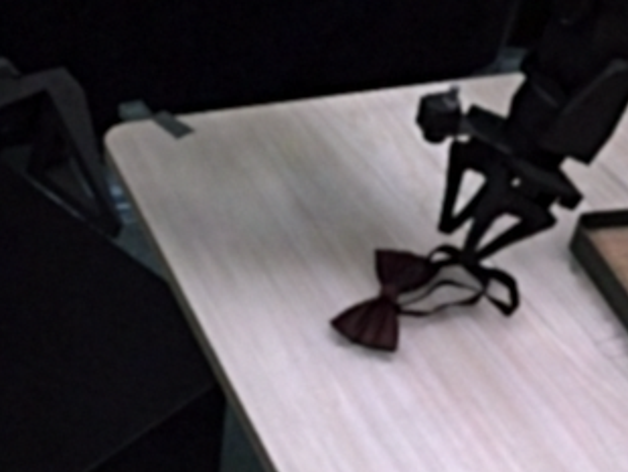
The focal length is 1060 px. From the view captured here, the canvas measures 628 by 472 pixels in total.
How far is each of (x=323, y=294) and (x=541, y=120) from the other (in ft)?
0.713

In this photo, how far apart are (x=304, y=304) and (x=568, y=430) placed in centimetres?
22.2

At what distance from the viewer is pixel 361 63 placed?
6.665 feet

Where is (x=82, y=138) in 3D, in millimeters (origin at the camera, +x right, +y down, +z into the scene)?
(-119, -50, 553)

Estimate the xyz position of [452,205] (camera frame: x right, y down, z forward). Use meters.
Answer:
(0.112, -0.024, 0.851)

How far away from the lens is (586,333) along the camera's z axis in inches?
33.03

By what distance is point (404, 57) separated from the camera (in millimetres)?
2081

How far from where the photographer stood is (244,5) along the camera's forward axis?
1839mm

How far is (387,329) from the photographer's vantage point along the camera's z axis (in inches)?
31.14

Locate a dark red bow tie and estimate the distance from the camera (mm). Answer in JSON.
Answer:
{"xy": [377, 315], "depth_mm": 804}

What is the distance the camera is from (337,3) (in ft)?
6.320

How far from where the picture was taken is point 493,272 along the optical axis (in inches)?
33.68

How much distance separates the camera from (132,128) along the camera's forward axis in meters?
0.985
